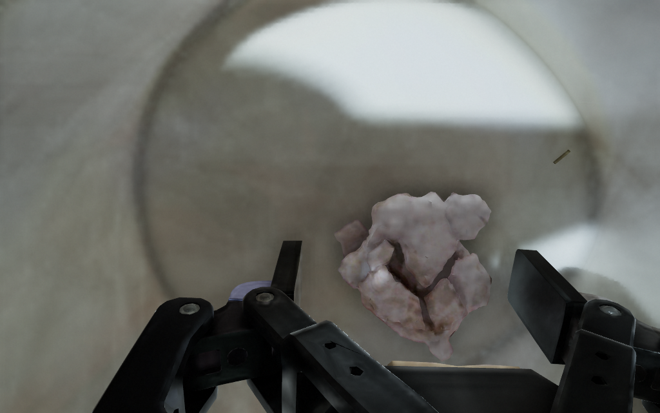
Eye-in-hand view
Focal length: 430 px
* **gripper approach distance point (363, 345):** 0.006 meters
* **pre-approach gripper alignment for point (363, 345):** 0.014 meters left, 0.047 meters down
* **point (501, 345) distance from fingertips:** 0.067 meters
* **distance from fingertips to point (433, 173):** 0.035 meters
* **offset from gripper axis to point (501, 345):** 0.047 meters right, 0.046 meters down
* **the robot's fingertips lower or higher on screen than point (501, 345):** higher
